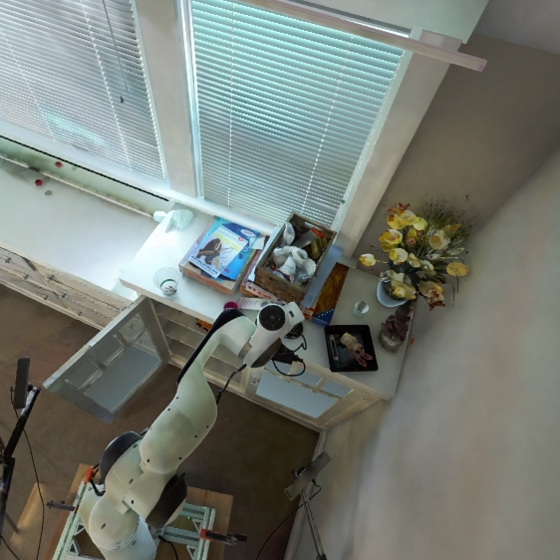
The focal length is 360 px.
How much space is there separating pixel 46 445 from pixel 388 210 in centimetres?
218.9

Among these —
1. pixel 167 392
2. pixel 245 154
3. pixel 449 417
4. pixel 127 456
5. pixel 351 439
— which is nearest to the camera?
pixel 127 456

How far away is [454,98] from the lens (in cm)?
88.4

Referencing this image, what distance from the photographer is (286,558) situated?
1.95m

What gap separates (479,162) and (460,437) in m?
0.69

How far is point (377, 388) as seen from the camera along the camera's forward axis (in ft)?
4.45

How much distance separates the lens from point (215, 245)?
1.48 m

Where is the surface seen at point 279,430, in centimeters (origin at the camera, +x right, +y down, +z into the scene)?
(-1.5, 88.1, 223.9)

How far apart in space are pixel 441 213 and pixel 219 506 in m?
1.31

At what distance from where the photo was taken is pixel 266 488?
6.861 feet

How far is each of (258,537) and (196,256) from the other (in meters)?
1.53

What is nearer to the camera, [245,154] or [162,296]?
[245,154]

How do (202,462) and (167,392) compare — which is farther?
(167,392)

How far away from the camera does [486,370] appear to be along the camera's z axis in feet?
2.76

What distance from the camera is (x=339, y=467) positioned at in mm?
1704

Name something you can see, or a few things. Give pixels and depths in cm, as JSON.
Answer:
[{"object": "open cabinet door", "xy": [95, 386], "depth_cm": 163.9}, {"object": "drawer", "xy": [111, 312], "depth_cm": 192.7}, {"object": "yellow flower bouquet", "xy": [433, 237], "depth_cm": 112.4}, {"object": "blue picture book", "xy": [244, 231], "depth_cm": 153.2}]

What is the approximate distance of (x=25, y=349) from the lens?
2.25m

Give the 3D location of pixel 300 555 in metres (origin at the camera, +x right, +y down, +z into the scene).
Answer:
(0.084, 1.272, 1.812)
